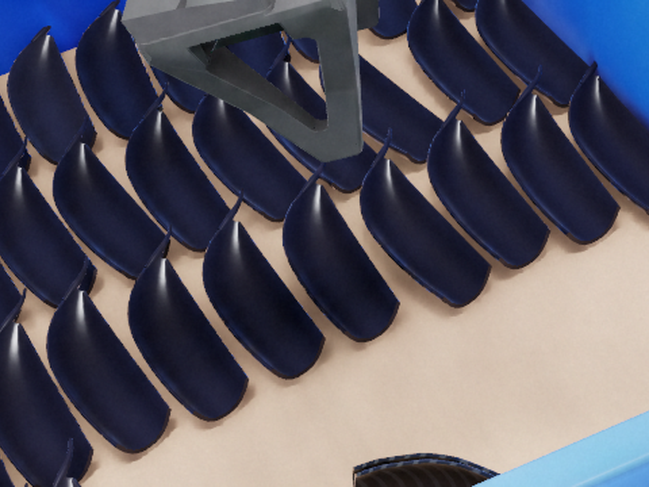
1. Camera-to-spot at 518,34 range, in mm? Leave out the unit.
1073
2. Which is at a greater distance from the camera, the spot at 279,58 or the spot at 313,379?
spot at 279,58
3. How far does the camera sit from the spot at 628,372, in mm? Leave out the unit.
895
4. ok so the spot at 20,45 and the spot at 223,341, which one is further away from the camera in this shot
spot at 20,45
5. What depth does the camera see the spot at 637,186 at, in mm? Leave out the unit.
977
